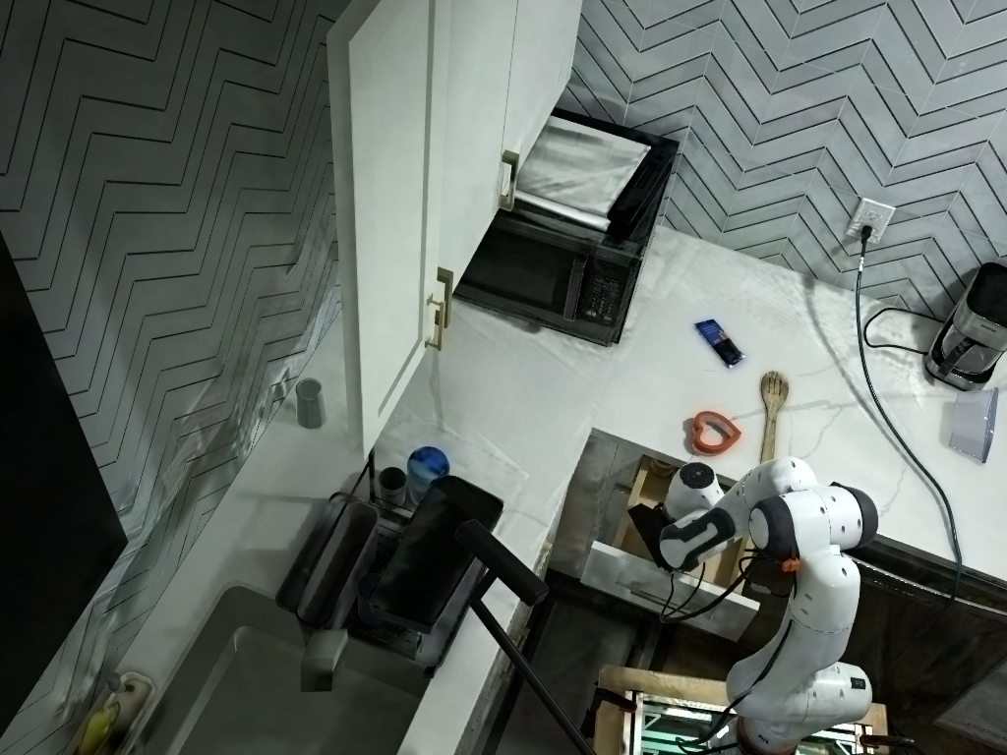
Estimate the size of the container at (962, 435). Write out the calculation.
Actual size ≈ 14.0 cm
Edge pixels: (967, 454), (976, 391)
Size in the image = √((976 − 967)² + (454 − 391)²) = 64 px
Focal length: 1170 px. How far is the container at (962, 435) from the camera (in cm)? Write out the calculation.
Distance = focal length × actual size ÷ size in the image = 1170 × 14.0 ÷ 64 = 255.9 cm
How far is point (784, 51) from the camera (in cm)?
240.3
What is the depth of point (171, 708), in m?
2.272
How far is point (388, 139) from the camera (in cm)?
156.7
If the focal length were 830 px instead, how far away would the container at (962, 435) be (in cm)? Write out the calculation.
Distance = focal length × actual size ÷ size in the image = 830 × 14.0 ÷ 64 = 181.6 cm
